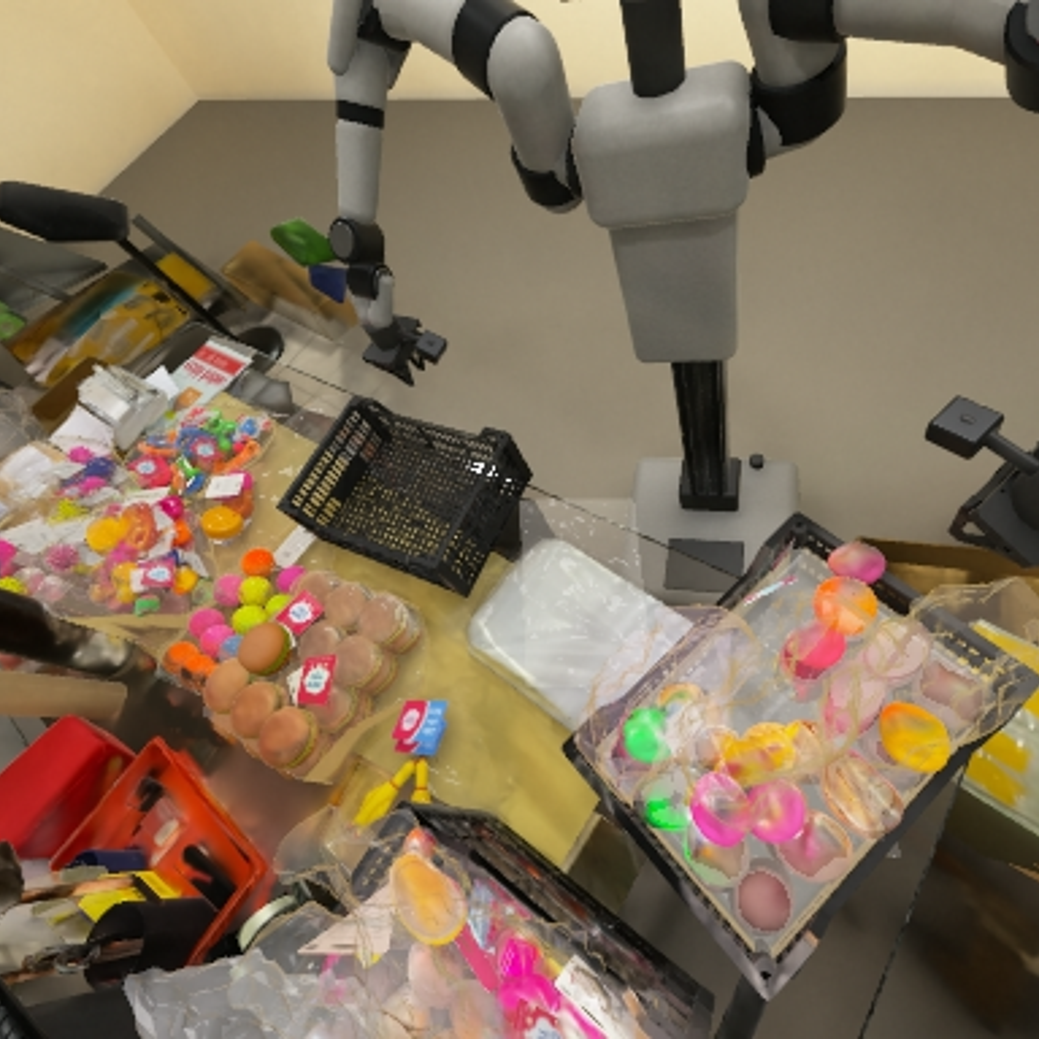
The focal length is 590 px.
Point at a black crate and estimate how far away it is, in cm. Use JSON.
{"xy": [436, 569], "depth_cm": 96.0}
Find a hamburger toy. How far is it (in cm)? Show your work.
Location: (296, 748)
Edge pixels: (288, 706), (288, 767)
Apparent size = 767 − 706 = 61 px
True size ≈ 8.7 cm
Depth = focal length × true size / apparent size = 590 × 8.7 / 61 = 84.1 cm
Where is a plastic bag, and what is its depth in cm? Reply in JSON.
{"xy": [823, 696], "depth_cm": 42.6}
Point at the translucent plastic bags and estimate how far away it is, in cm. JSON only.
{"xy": [496, 634], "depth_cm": 99.1}
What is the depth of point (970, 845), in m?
1.30
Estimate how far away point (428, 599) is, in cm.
108.8
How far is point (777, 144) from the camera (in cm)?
65.6
